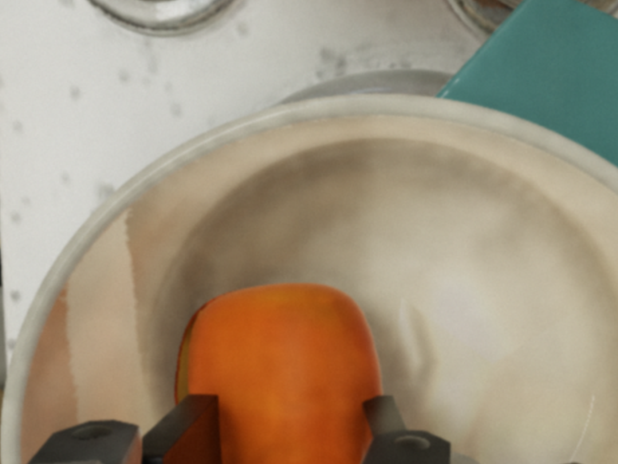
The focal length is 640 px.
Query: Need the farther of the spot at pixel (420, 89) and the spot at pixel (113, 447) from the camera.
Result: The spot at pixel (420, 89), by depth.
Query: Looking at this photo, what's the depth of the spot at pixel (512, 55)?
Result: Depth: 0.091 metres.
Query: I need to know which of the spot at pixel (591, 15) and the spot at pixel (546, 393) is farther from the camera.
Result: That's the spot at pixel (546, 393).
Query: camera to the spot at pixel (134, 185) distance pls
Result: 0.098 metres from the camera.
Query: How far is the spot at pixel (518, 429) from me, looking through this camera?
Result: I'd estimate 0.153 metres.
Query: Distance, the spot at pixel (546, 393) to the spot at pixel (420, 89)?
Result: Looks like 0.080 metres.
